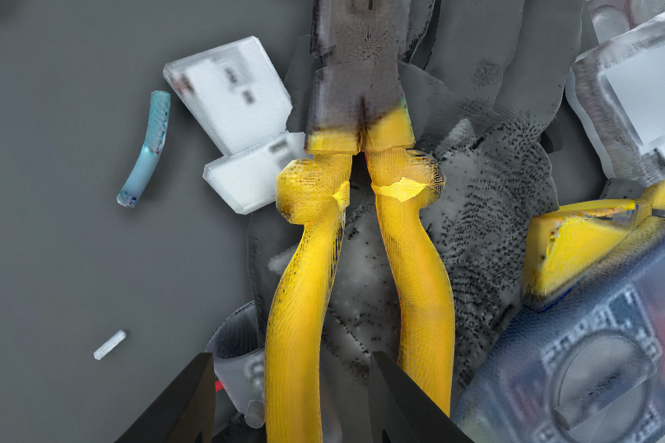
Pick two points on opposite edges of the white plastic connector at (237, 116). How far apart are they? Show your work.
Real size ≈ 4.9 cm
Edges: (211, 49), (272, 201)
Size in the image = √((272 − 211)² + (201 − 49)²) = 164 px
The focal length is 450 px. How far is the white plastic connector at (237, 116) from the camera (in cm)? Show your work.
Distance = focal length × real size ÷ size in the image = 450 × 4.9 ÷ 164 = 13.4 cm
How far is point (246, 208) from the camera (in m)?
0.138
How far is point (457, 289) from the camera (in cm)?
16.5
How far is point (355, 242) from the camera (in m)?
0.148
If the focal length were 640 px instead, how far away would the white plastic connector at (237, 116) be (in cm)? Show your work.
Distance = focal length × real size ÷ size in the image = 640 × 4.9 ÷ 164 = 19.1 cm
